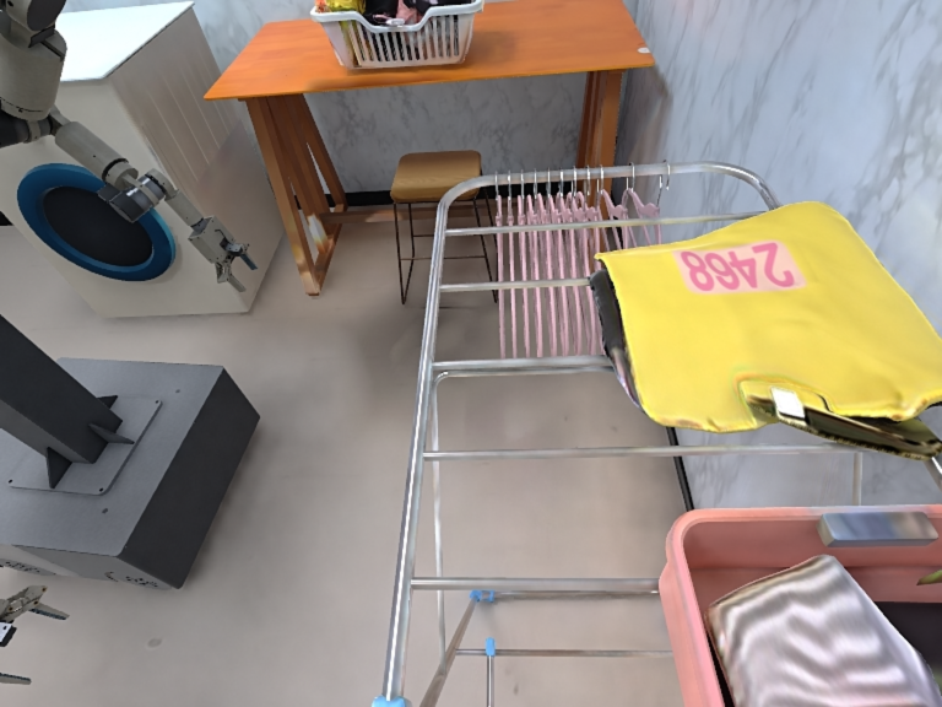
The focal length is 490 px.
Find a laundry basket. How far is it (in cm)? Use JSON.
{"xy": [333, 33], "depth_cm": 126.6}
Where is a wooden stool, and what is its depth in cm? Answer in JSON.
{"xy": [421, 185], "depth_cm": 153.6}
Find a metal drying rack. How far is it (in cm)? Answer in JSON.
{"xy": [407, 545], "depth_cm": 40.0}
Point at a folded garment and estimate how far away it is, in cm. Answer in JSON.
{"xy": [794, 408], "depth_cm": 44.7}
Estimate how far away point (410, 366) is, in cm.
163.8
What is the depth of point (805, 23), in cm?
73.8
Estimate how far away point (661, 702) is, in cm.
101.3
